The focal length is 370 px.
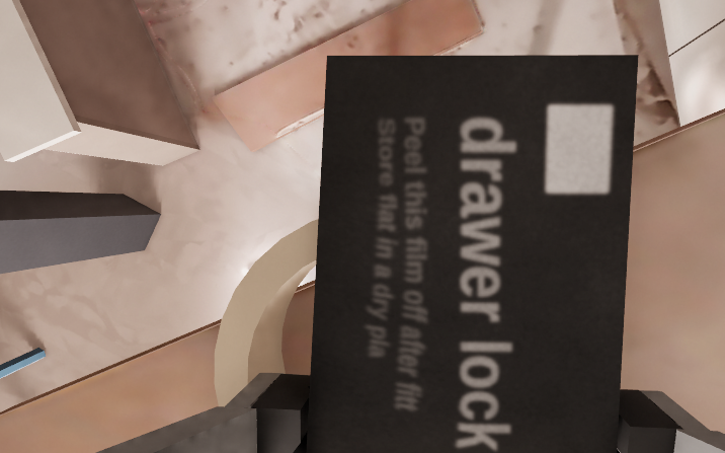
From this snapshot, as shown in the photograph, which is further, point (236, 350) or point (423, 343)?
point (236, 350)

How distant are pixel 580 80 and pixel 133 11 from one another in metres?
1.571

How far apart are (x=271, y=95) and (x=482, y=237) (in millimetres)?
1291

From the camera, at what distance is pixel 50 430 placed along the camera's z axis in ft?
0.467

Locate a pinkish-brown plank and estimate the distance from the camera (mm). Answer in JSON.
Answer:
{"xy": [257, 102], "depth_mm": 1266}

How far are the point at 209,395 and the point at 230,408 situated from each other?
0.222 ft

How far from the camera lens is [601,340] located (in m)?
0.061

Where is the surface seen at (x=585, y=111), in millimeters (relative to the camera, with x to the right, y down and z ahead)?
(40, -20, 59)

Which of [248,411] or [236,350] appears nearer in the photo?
[248,411]

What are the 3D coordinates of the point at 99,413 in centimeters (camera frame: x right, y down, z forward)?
(-8.5, 6.4, 13.8)

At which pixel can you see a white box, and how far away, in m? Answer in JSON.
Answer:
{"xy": [31, 56], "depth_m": 0.886}

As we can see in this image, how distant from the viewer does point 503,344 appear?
6.4 cm

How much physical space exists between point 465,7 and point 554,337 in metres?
1.287

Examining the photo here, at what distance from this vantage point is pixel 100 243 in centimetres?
120.7

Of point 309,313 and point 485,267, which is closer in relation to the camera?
point 485,267

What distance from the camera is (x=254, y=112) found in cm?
127.0

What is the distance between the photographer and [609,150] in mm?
59

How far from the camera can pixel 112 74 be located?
1.100 m

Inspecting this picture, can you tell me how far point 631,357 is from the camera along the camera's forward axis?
10.1 cm
